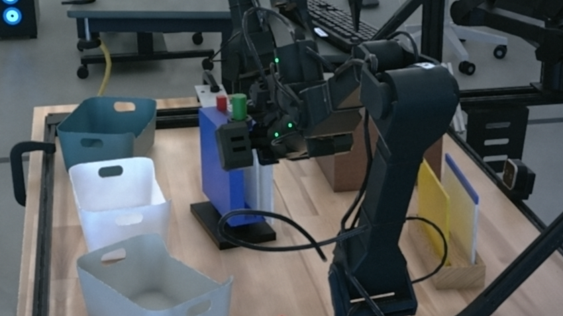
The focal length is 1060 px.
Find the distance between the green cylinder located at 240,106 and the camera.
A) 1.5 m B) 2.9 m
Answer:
A)
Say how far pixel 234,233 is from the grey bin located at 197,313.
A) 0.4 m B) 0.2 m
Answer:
B)
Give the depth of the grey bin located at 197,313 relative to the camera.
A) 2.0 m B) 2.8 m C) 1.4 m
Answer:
C)
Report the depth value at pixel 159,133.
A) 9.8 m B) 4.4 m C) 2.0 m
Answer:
C)
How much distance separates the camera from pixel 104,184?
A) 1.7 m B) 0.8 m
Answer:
A)
